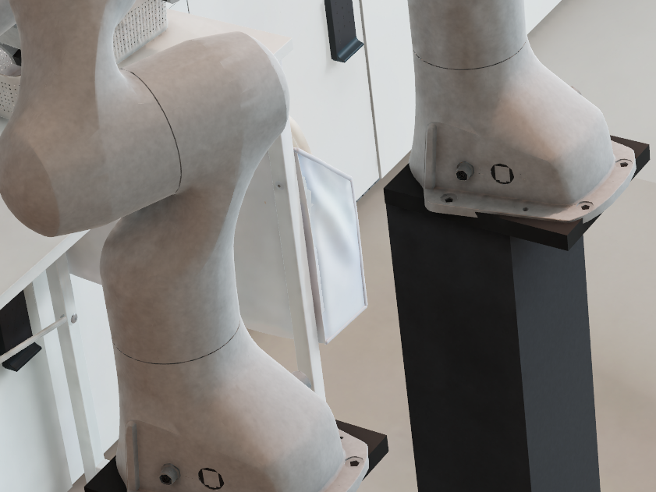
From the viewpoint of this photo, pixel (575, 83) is 15ft away.
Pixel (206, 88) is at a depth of 8ft.
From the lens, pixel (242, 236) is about 11ft away.
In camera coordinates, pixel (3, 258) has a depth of 9ft.
